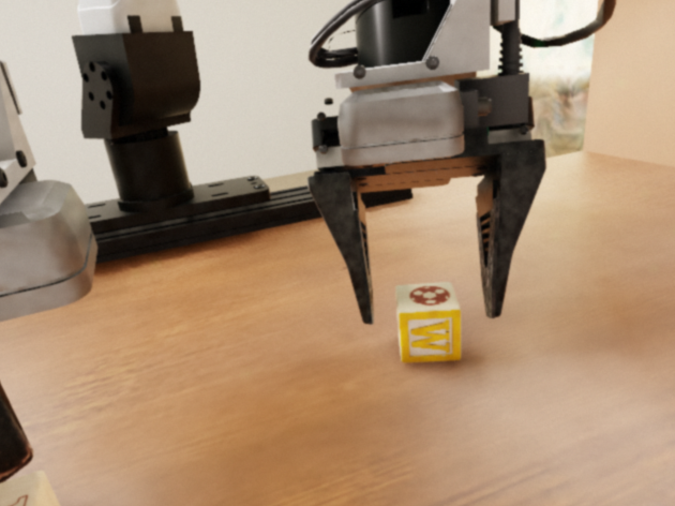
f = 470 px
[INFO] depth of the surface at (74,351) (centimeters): 28.6
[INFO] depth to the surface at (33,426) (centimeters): 22.7
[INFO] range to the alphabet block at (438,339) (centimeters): 23.4
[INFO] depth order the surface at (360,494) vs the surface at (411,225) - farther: surface at (411,225)
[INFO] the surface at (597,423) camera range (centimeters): 19.2
